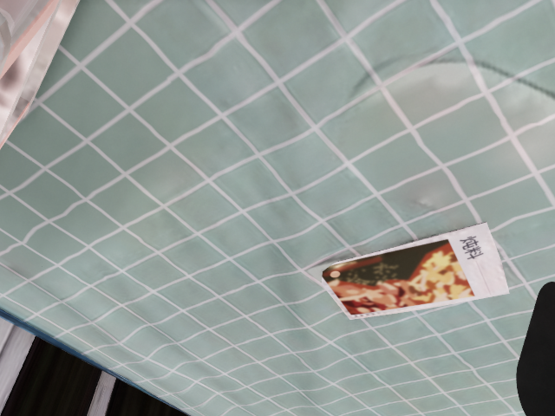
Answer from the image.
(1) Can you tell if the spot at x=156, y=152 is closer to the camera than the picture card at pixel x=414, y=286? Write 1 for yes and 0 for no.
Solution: 1
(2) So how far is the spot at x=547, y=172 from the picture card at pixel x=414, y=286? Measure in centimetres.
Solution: Approximately 14.6 centimetres
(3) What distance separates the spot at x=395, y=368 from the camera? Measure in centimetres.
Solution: Approximately 56.0 centimetres
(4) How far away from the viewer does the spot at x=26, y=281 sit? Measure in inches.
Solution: Approximately 19.5 inches
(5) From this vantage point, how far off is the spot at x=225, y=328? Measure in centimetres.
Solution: Approximately 53.0 centimetres
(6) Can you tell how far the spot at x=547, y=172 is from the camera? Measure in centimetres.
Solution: Approximately 35.0 centimetres
